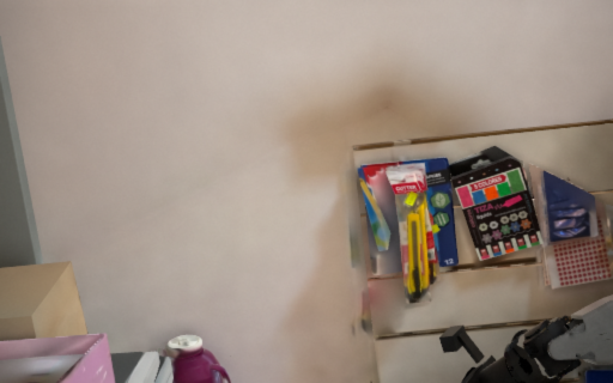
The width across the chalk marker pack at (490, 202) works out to 0.1 metres.
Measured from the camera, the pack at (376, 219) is 1.6 metres away.
